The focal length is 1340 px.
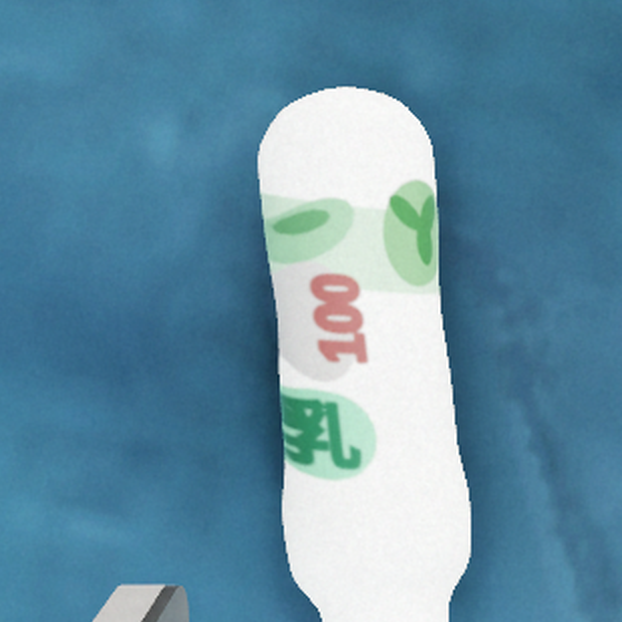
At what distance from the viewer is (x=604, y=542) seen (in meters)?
0.27

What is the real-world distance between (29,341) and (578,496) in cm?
12.2

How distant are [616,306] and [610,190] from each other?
0.090ft

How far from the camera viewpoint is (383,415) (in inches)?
9.80

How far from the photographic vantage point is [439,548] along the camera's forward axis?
245 millimetres

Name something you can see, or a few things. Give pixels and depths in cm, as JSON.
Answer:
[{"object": "white bottle", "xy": [377, 383], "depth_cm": 25.1}]

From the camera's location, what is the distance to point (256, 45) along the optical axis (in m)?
0.32

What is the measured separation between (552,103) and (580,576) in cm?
10.7

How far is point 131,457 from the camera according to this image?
0.951 ft

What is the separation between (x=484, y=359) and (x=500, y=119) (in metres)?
0.06

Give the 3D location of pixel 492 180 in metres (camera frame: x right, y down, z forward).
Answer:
(0.041, -0.029, 0.300)

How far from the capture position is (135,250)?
30.3cm

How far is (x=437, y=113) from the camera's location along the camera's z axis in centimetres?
30.6

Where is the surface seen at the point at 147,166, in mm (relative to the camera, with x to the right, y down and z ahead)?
(-36, -32, 309)

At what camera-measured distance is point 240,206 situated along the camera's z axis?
0.30m
